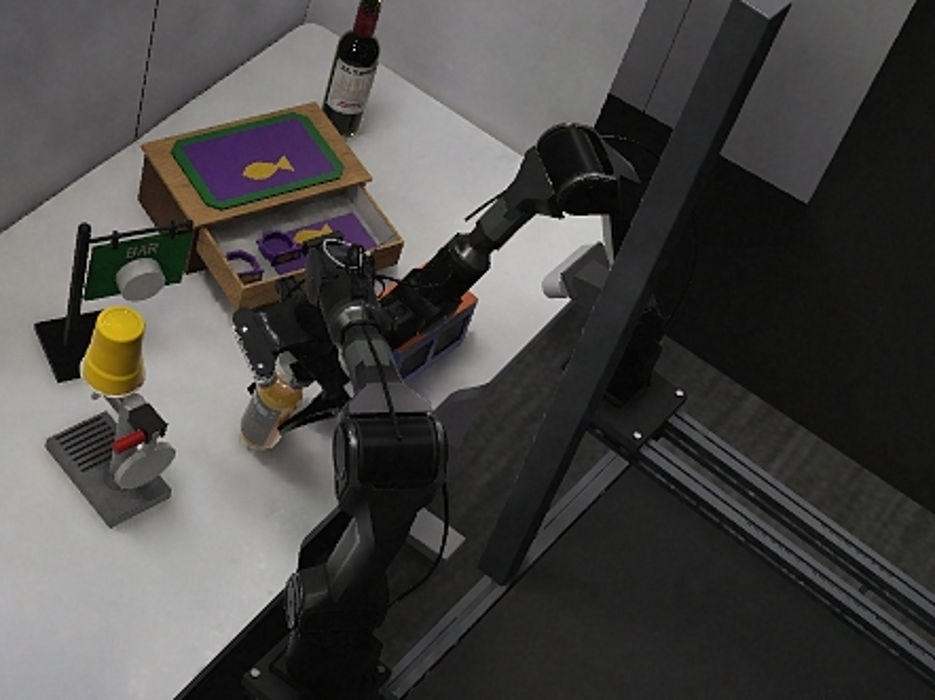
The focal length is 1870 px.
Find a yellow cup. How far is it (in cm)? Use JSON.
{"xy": [113, 377], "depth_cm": 203.3}
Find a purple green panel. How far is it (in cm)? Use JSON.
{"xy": [305, 161], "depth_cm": 245.6}
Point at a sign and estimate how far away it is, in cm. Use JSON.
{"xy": [108, 261], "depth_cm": 219.6}
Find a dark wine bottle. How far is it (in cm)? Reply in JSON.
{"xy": [352, 53], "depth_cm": 254.1}
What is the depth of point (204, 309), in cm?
238.7
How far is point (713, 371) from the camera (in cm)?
356.7
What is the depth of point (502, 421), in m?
3.365
